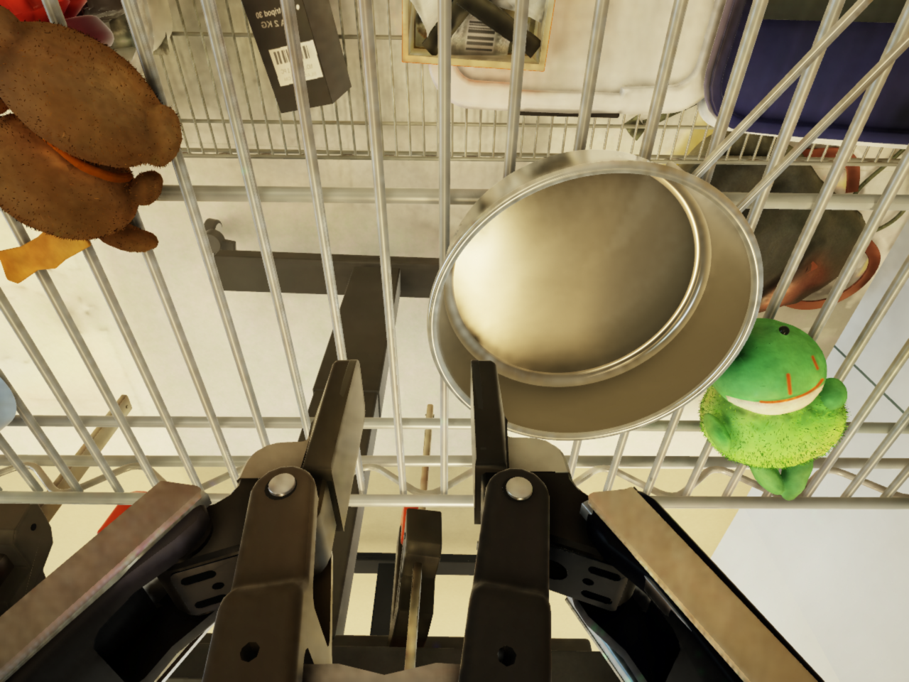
does the gripper's pointing line pass within 4.7cm of the silver pot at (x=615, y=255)
=> no
I need to know whether the green plush toy at (x=788, y=424) is less than 5.8cm from the hand's fingertips.
=> no
gripper has to go left to reach the brown plush toy at (x=59, y=147)?
=> yes
Distance the end effector must still advance to come level with the silver pot in centimetres? Round it.
=> 5cm
